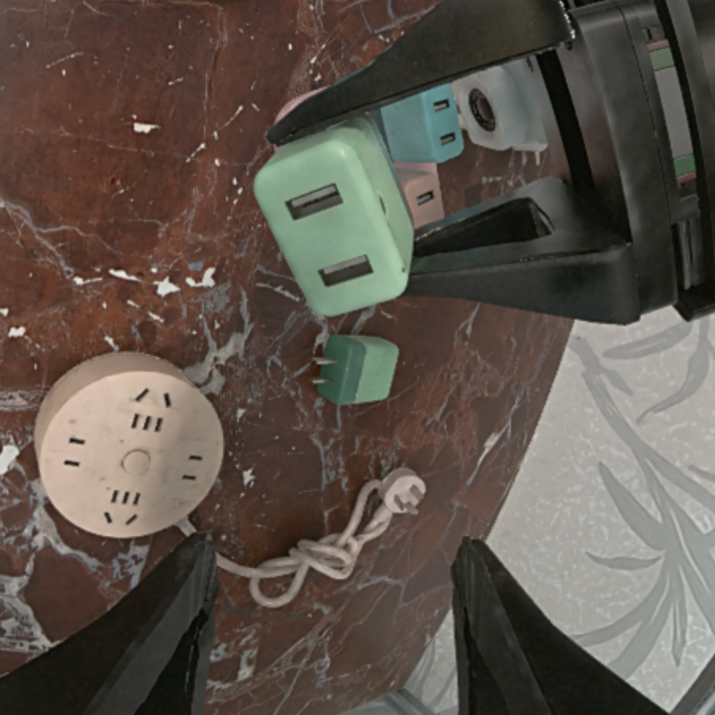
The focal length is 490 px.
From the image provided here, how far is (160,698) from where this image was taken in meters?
0.073

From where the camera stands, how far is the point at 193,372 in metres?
0.267

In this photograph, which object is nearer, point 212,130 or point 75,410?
point 75,410

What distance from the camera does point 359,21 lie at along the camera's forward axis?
0.254 m

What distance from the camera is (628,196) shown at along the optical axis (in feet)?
0.286

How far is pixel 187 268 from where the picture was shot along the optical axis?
244 millimetres

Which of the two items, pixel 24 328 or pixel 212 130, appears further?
pixel 212 130

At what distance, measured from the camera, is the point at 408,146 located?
0.775 feet

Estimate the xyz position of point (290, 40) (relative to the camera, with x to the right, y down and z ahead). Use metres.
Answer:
(-0.037, -0.176, 0.232)

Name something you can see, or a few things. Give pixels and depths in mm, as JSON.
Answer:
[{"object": "beige power cord", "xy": [404, 484], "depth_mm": 390}, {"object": "beige round power strip", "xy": [133, 431], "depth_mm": 224}, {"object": "green plug", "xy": [356, 370], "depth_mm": 310}]

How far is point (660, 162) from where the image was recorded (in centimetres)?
8.2

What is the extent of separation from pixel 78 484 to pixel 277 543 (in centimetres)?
18.2

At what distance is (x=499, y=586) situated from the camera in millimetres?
76

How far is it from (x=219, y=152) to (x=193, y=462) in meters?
0.166

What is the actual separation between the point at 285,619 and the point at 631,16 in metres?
0.463

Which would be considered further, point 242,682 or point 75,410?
point 242,682

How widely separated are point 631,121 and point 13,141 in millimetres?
231

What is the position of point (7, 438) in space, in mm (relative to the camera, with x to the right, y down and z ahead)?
(-179, 49, 208)
